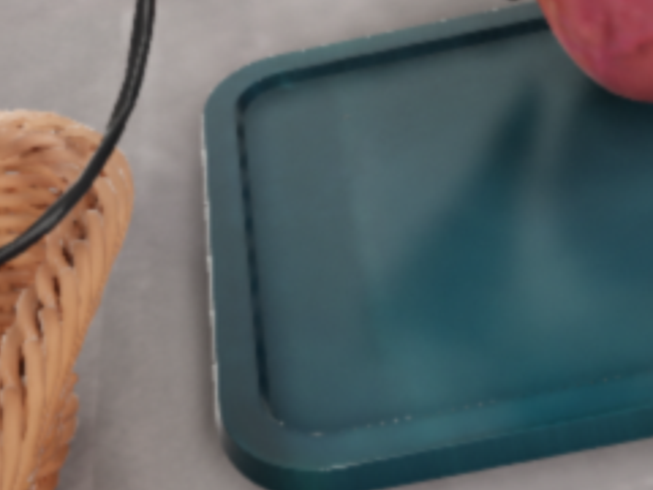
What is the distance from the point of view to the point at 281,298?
31.5cm

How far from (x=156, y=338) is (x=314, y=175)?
0.066m

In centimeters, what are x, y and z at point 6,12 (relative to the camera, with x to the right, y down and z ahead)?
(-11.9, -8.6, 45.7)

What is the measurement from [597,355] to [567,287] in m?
0.023

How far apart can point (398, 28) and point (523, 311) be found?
5.47 inches

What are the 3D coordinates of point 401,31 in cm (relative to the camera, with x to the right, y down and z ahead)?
(2.3, -6.7, 38.7)

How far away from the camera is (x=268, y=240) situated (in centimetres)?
33.1

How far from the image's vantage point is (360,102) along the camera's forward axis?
370 mm

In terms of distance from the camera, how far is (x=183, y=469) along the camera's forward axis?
28.6cm

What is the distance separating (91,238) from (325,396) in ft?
0.229

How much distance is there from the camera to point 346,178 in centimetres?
34.5

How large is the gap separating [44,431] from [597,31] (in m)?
0.173

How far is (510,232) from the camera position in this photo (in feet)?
1.042

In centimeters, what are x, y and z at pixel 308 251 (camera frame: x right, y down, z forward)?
(-0.5, 0.2, 32.6)

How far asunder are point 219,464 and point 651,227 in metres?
0.121

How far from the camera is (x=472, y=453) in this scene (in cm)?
26.9

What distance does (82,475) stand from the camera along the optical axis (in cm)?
29.0

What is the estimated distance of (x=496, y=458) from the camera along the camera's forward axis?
0.270m
